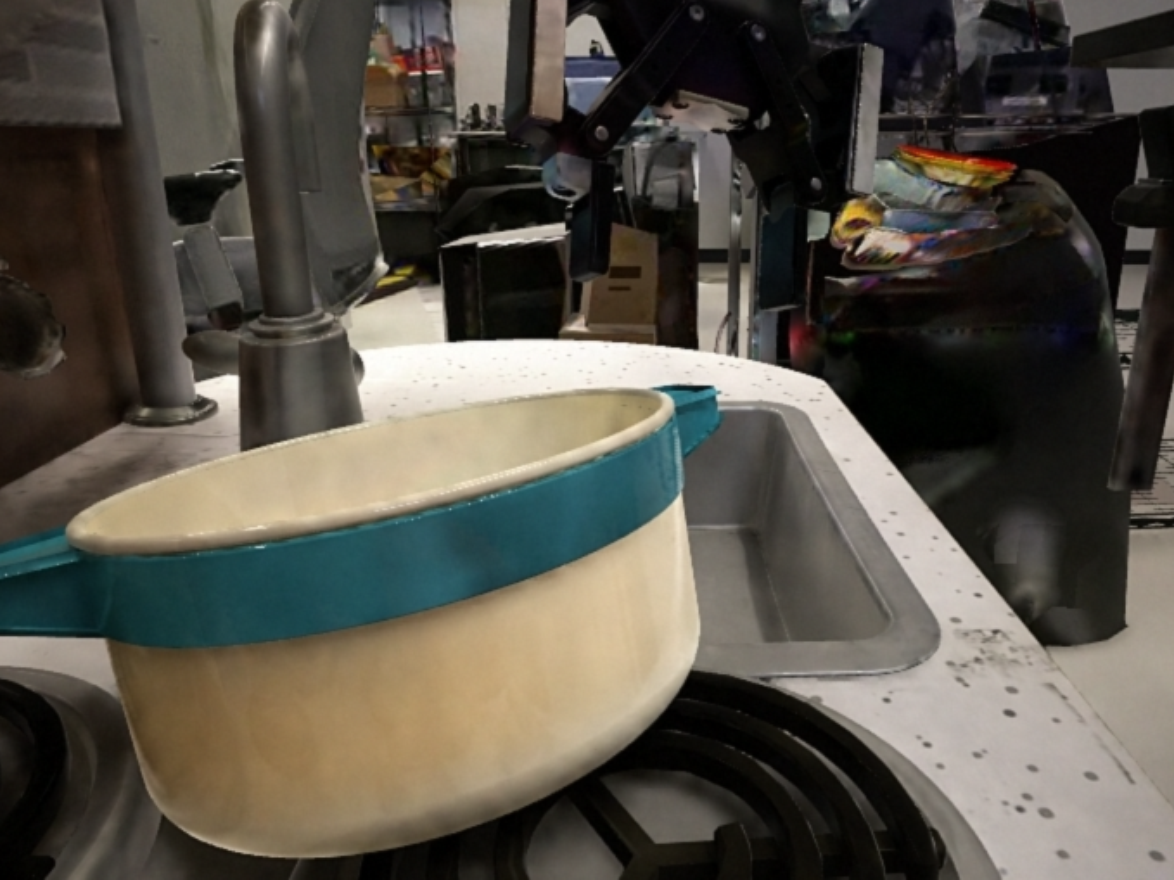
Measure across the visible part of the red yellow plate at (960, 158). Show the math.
Physical span ≈ 13.6 cm
Edges: (895, 147), (1014, 169)
Span in pixels = √((1014 − 895)² + (169 − 147)²) = 121 px
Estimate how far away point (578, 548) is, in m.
0.143
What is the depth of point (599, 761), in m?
0.150
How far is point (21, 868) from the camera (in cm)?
15.3
